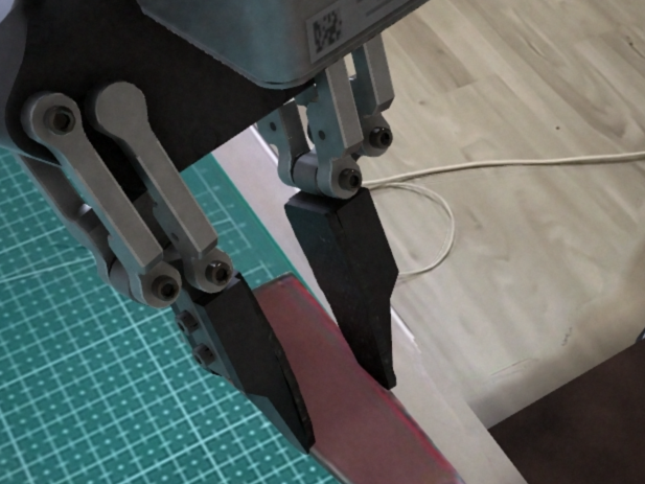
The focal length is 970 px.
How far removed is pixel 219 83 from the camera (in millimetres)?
205

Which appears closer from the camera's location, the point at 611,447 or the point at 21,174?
the point at 21,174

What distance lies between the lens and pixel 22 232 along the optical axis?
1.148 feet

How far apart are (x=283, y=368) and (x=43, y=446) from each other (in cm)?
10.6

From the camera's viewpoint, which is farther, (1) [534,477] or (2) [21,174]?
(1) [534,477]

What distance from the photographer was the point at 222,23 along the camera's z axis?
0.488ft

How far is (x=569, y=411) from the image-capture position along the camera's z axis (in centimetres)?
68.7

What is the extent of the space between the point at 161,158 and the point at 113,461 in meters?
0.137

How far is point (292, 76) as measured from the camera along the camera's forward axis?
5.88 inches

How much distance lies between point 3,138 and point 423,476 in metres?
0.136

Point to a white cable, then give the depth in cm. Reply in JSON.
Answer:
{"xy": [456, 175], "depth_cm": 140.2}

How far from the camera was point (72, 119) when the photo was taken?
0.178 m

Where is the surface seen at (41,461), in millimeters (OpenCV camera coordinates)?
(-86, 67, 296)

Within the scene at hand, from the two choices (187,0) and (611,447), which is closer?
(187,0)

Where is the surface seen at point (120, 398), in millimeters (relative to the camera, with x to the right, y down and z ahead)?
(-65, 50, 310)

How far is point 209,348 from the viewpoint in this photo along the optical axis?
0.229m

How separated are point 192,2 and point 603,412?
600 mm

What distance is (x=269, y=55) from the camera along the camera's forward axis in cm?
14.6
